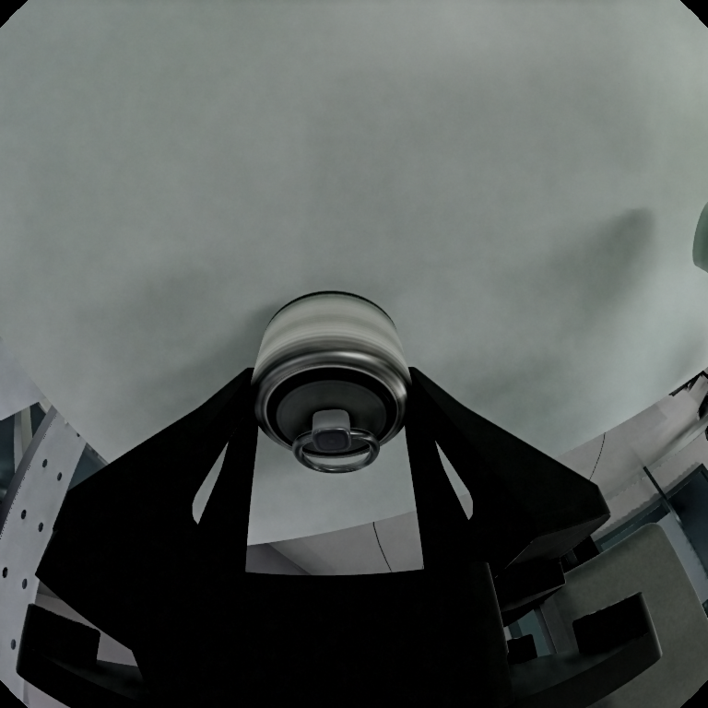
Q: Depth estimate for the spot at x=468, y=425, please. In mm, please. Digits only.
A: 70
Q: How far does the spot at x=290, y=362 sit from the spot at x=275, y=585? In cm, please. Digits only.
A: 5.8
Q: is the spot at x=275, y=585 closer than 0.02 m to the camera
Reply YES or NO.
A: NO.
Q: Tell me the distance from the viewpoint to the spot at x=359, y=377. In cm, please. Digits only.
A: 8.7
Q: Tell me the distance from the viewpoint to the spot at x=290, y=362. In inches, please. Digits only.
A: 3.4
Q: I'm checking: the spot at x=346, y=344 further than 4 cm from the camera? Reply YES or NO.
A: YES.
